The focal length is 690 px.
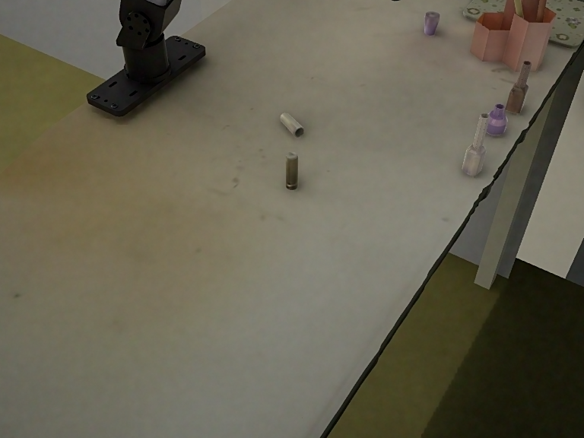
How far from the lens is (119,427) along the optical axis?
2.147 ft

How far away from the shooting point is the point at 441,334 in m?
1.611

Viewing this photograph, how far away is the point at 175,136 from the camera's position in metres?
0.957

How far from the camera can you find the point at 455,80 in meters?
1.051

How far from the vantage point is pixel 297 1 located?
1.218 meters

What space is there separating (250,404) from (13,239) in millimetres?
367

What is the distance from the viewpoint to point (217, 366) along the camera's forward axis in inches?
27.59

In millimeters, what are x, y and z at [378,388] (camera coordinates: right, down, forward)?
(191, 374, 1513)

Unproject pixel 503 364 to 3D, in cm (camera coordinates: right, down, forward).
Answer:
(47.9, 33.0, 155.5)

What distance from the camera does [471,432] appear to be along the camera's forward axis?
1.441m

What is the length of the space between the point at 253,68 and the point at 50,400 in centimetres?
60.2

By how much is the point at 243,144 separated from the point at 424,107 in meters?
0.274

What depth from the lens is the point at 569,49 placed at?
1.109 meters

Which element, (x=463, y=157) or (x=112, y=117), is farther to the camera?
(x=112, y=117)

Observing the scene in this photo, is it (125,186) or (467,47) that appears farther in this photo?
(467,47)

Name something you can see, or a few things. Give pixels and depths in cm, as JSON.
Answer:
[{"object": "brown nail polish bottle", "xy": [518, 103], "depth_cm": 97.8}, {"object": "purple nail polish bottle", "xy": [497, 115], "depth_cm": 94.2}]

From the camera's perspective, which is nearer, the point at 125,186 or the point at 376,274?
the point at 376,274

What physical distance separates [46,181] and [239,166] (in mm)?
252
